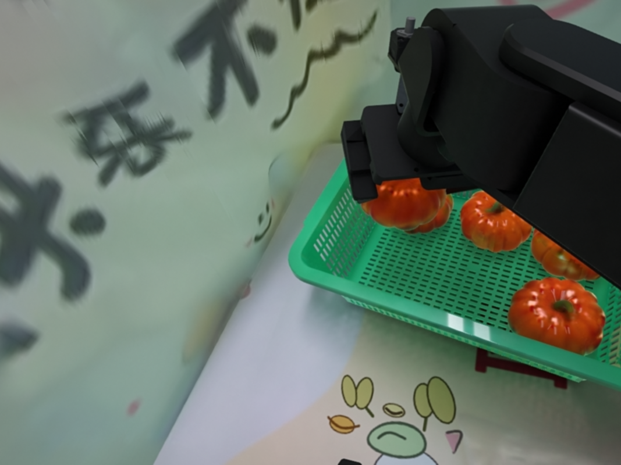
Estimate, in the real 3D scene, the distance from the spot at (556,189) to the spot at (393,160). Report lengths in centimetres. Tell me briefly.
The straight-line distance between the spot at (556,189) and the spot at (393,160) is 14.3 cm.

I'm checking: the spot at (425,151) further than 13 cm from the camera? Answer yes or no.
Yes.

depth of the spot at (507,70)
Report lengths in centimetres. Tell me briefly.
Looking through the camera, the spot at (507,70) is about 19.1 cm away.

